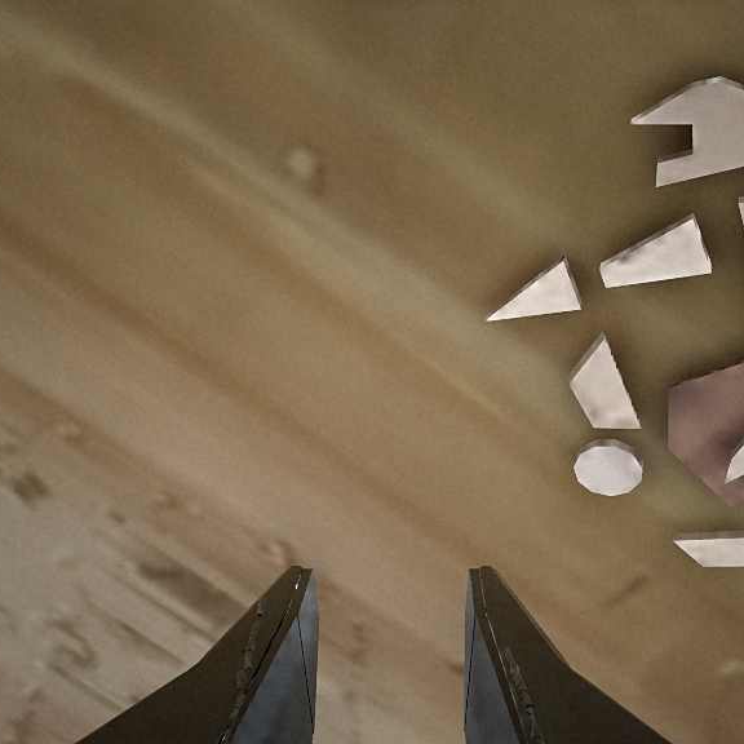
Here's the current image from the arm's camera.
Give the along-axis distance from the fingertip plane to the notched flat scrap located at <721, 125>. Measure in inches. 1.7 inches
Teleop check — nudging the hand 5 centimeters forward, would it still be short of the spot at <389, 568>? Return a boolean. false
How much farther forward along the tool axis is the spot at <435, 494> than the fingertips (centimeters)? 3.9 centimeters
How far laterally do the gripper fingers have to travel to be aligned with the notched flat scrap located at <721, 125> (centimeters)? right by 3.9 centimeters
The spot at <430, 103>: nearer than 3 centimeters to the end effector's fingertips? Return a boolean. false
